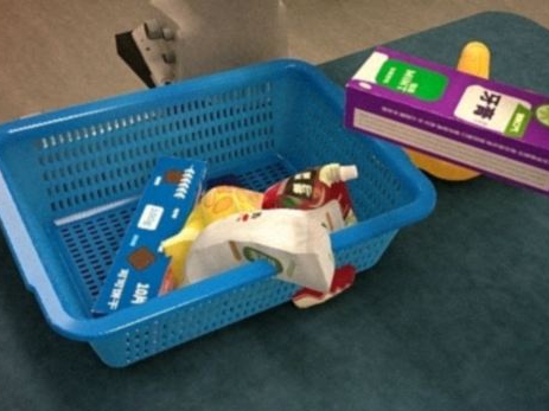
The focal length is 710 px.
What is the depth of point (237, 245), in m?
0.57
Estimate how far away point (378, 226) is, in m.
0.60
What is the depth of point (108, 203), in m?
0.73
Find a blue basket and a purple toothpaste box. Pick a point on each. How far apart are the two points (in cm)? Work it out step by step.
Blue basket: at (19, 214), depth ≈ 56.8 cm
Purple toothpaste box: at (508, 130), depth ≈ 45.7 cm
Offset across the image ≈ 36.6 cm
Depth offset = 56.8 - 45.7 = 11.1 cm
Total distance = sqrt(offset across the image^2 + depth offset^2) = sqrt(36.6^2 + 11.1^2) = 38.2 cm
